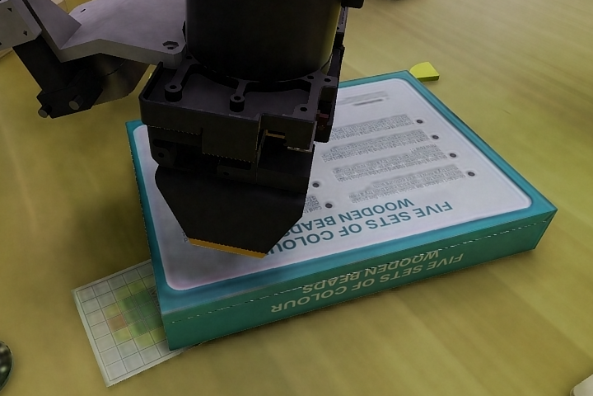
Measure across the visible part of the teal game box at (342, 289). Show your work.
True size ≈ 22.2 cm
Endpoints: (166, 338), (541, 236)
Size in the image = sqrt((541 - 166)^2 + (338 - 236)^2) = 389 px
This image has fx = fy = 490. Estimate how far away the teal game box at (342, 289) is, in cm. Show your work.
Distance = focal length * true size / size in the image = 490 * 22.2 / 389 = 28.0 cm
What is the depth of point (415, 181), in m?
0.293
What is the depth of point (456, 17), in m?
0.526
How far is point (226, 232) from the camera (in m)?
0.210
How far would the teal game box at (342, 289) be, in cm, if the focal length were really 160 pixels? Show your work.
Distance = focal length * true size / size in the image = 160 * 22.2 / 389 = 9.1 cm
